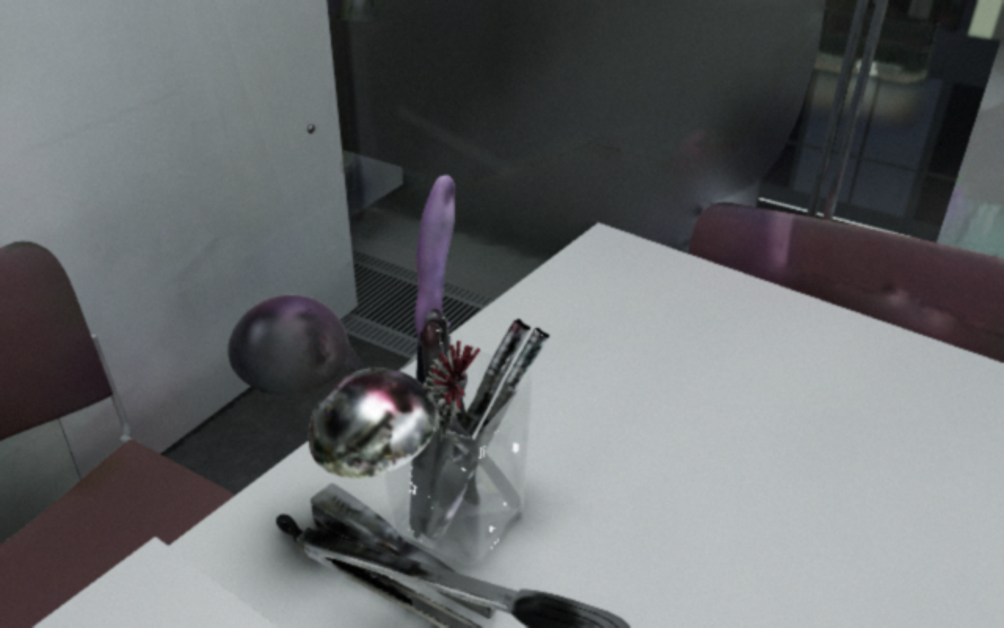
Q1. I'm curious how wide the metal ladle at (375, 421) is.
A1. around 8.4 cm

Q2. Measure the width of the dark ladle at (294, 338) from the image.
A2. around 8.5 cm

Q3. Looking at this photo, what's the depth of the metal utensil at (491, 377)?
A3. around 77.1 cm

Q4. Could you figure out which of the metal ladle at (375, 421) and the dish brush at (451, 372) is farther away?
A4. the dish brush

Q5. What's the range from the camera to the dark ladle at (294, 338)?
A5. around 66.7 cm

